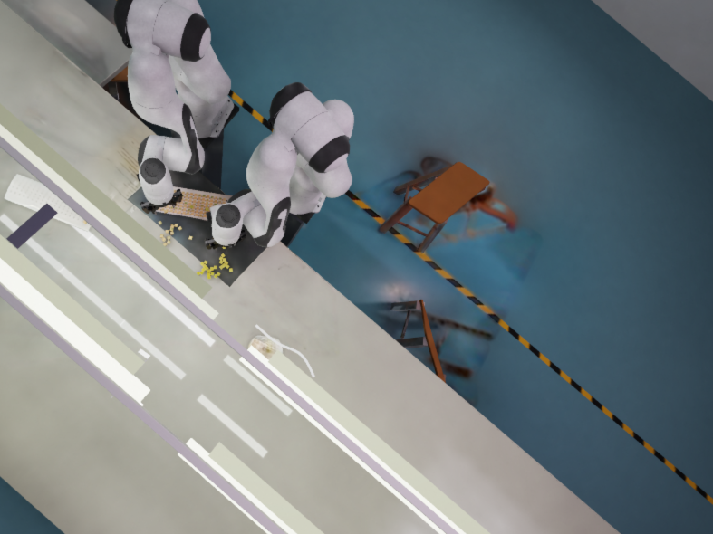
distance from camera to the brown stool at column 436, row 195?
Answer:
2257 millimetres.
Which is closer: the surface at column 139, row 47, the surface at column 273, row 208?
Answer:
Closer: the surface at column 139, row 47
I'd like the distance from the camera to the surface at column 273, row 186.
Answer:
The surface at column 273, row 186 sits about 1123 millimetres away.
